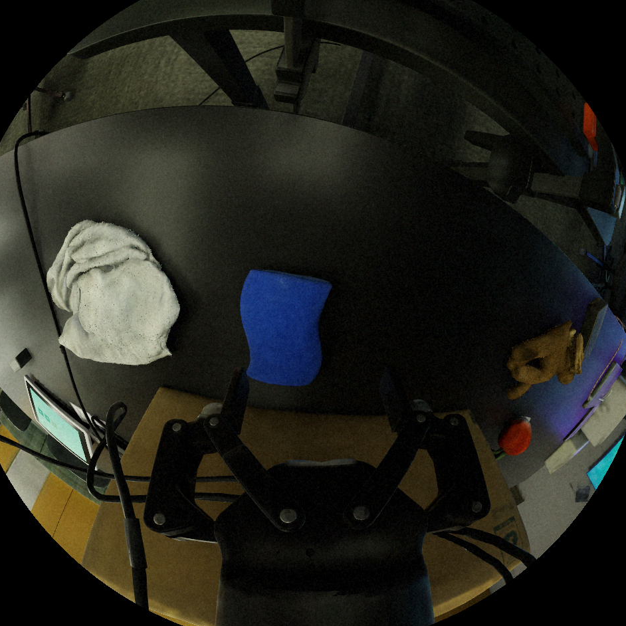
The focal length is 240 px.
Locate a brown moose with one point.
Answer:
[544, 347]

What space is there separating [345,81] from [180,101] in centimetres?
65.8

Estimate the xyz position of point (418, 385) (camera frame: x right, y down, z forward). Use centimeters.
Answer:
(13.1, 9.1, 26.7)

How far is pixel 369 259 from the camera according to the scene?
190 millimetres

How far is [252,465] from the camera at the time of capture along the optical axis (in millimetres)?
79

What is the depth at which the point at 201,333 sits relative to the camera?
0.733 ft

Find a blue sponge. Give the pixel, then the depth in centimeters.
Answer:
(294,303), 18.3 centimeters

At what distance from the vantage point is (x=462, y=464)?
0.252 ft

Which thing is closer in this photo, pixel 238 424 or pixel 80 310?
pixel 238 424

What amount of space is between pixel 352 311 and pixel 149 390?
29.8cm

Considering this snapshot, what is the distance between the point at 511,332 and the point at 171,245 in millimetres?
398

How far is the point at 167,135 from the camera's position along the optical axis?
0.428 feet

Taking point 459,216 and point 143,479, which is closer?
point 143,479

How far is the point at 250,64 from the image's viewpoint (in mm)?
523

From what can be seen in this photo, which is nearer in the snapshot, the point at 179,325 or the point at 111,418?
the point at 111,418

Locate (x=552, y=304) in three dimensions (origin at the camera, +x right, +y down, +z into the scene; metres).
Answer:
(0.343, -0.007, 0.217)

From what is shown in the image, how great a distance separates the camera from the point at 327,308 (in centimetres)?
21.2

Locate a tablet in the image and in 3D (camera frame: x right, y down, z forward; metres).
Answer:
[79, 440], at (-0.592, 0.339, 0.333)

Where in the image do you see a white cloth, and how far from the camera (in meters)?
[107,318], 0.167 meters

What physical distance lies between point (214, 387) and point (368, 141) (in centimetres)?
29.7

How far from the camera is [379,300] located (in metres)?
0.21
